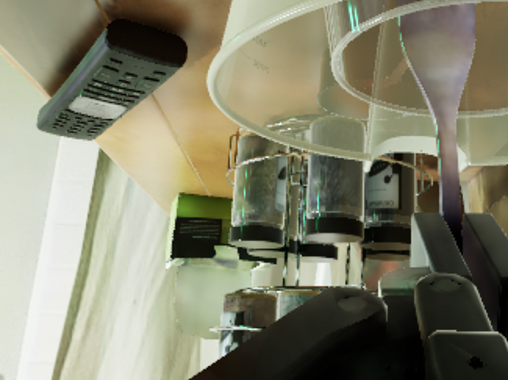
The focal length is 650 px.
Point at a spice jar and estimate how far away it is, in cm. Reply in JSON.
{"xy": [344, 199], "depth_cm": 47.5}
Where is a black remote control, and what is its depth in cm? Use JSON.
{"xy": [132, 46], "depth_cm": 38.3}
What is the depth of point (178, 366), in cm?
142.6
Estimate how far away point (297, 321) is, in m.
0.11
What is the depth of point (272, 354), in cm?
10.1
